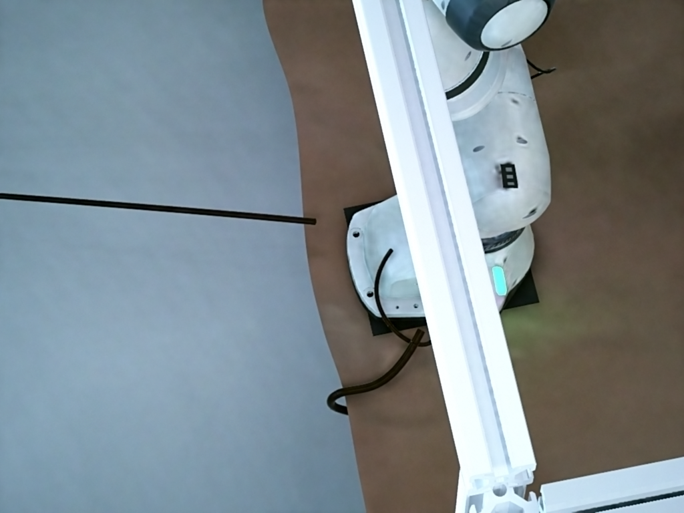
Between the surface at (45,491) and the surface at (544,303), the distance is 1.0 m.
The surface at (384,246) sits 2.6 m from the camera.
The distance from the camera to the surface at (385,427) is 2.6 m.
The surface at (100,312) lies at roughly 3.5 m from the camera.
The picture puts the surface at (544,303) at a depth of 2.7 m.
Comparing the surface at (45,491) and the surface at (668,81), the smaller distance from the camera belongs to the surface at (668,81).
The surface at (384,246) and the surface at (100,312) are 1.0 m apart.
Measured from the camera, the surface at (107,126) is 3.6 m away.
